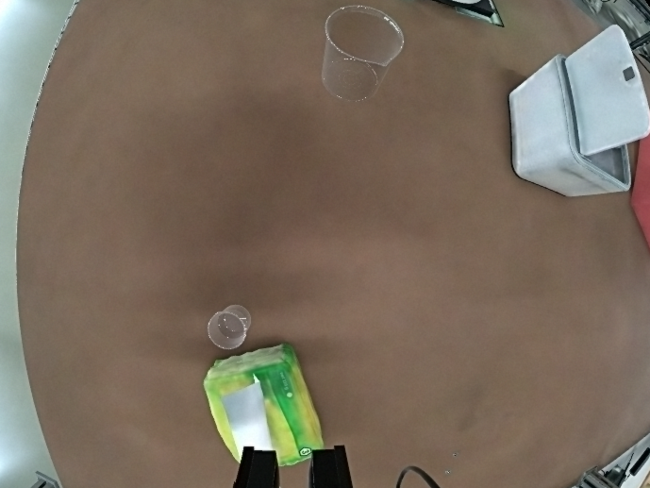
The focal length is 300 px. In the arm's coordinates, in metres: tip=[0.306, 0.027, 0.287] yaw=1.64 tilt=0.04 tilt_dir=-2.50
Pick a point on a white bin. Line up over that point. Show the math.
White bin: at (556, 122)
Spot straight below the gripper: (295, 339)
Error right in the picture ≈ 0.294 m
Error up in the picture ≈ 0.246 m
Picture right, in the arm's axes = (cos(yaw), sin(yaw)) = (cos(1.64), sin(1.64)) = (-0.069, 0.998)
Picture up, in the arm's axes = (-sin(yaw), cos(yaw)) = (-0.998, -0.069)
Move = error right × picture right + error up × picture up = 0.294 × (-0.069, 0.998) + 0.246 × (-0.998, -0.069) = (-0.266, 0.276) m
Goal = tip + move = (0.306, 0.027) + (-0.266, 0.276) = (0.040, 0.303) m
Distance to move = √((-0.266)² + 0.276²) = 0.383 m
Lined up before moving (within 0.02 m)? 0.383 ≥ 0.02, so no
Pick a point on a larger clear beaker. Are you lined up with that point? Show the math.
Larger clear beaker: at (353, 79)
Spot straight below the gripper: (295, 339)
Error right in the picture ≈ 0.059 m
Error up in the picture ≈ 0.274 m
Picture right, in the arm's axes = (cos(yaw), sin(yaw)) = (cos(1.64), sin(1.64)) = (-0.069, 0.998)
Picture up, in the arm's axes = (-sin(yaw), cos(yaw)) = (-0.998, -0.069)
Move = error right × picture right + error up × picture up = 0.059 × (-0.069, 0.998) + 0.274 × (-0.998, -0.069) = (-0.278, 0.040) m
Goal = tip + move = (0.306, 0.027) + (-0.278, 0.040) = (0.028, 0.067) m
Distance to move = √((-0.278)² + 0.040²) = 0.281 m
Lined up (within 0.02 m)? 0.281 ≥ 0.02, so no
